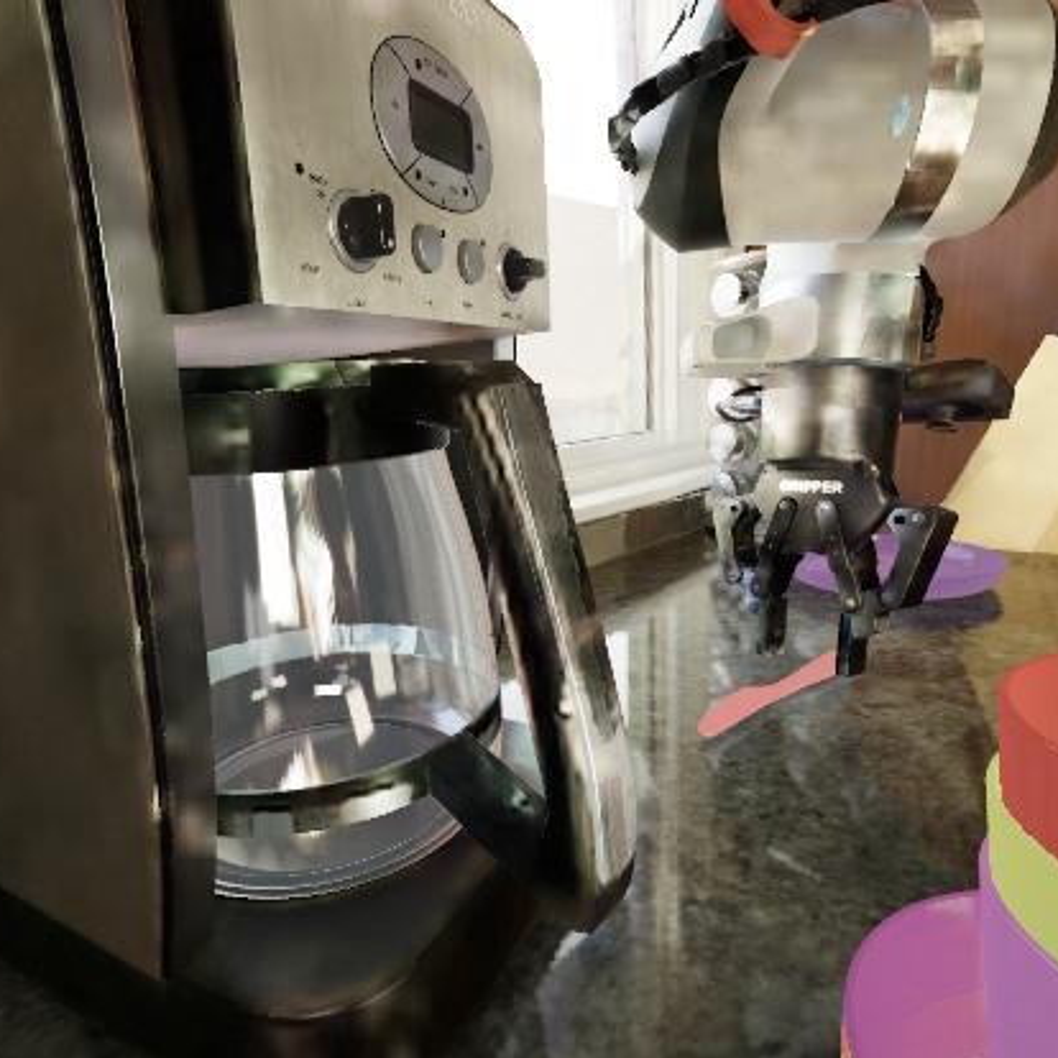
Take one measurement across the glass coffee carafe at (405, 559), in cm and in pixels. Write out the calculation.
Physical size: about 16.4 cm
Opposite edges: (392, 363), (426, 855)
Size in pixels = sqrt((426 - 392)^2 + (855 - 363)^2) = 493 px
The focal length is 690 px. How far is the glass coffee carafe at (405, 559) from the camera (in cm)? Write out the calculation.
Distance = focal length * physical size / size in pixels = 690 * 16.4 / 493 = 23.0 cm
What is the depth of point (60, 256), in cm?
15.3
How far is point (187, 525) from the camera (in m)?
0.175
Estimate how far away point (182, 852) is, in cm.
19.6
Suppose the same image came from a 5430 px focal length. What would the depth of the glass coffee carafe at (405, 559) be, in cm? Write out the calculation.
Distance = focal length * physical size / size in pixels = 5430 * 16.4 / 493 = 180.6 cm
